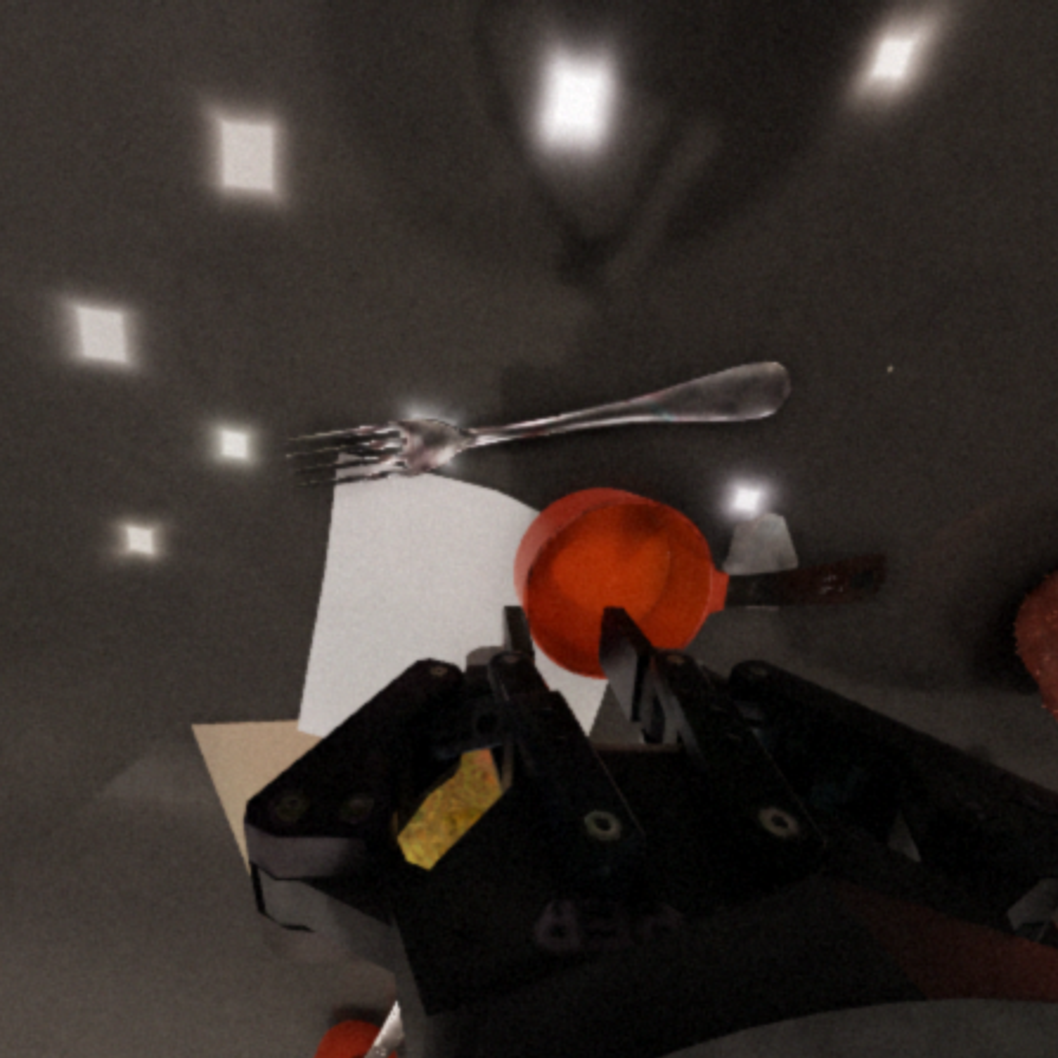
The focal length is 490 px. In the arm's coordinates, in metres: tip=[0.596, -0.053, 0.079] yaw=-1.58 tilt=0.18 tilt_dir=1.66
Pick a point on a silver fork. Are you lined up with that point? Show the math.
Silver fork: pixel (689, 401)
Going straight down, the gripper lands at: (561, 586)
Error right in the picture ≈ 0.045 m
Error up in the picture ≈ 0.076 m
Picture right, in the arm's axes = (cos(yaw), sin(yaw)) = (cos(-1.58), sin(-1.58)) = (-0.009, -1.000)
Picture up, in the arm's axes = (-sin(yaw), cos(yaw)) = (1.000, -0.009)
Move = error right × picture right + error up × picture up = 0.045 × (-0.009, -1.000) + 0.076 × (1.000, -0.009) = (0.076, -0.046) m
New position = tip + move = (0.596, -0.053) + (0.076, -0.046) = (0.672, -0.099) m
Distance to move = √(0.076² + (-0.046)²) = 0.089 m
Lined up (within 0.02 m)? 0.089 ≥ 0.02, so no
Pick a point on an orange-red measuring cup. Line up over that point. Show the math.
Orange-red measuring cup: pixel (640, 557)
Going straight down, the gripper lands at: (561, 586)
Error right in the picture ≈ 0.033 m
Error up in the picture ≈ 0.012 m
Picture right, in the arm's axes = (cos(yaw), sin(yaw)) = (cos(-1.58), sin(-1.58)) = (-0.009, -1.000)
Picture up, in the arm's axes = (-sin(yaw), cos(yaw)) = (1.000, -0.009)
Move = error right × picture right + error up × picture up = 0.033 × (-0.009, -1.000) + 0.012 × (1.000, -0.009) = (0.012, -0.033) m
New position = tip + move = (0.596, -0.053) + (0.012, -0.033) = (0.608, -0.086) m
Distance to move = √(0.012² + (-0.033)²) = 0.035 m
Lined up before moving (within 0.02 m)? 0.035 ≥ 0.02, so no
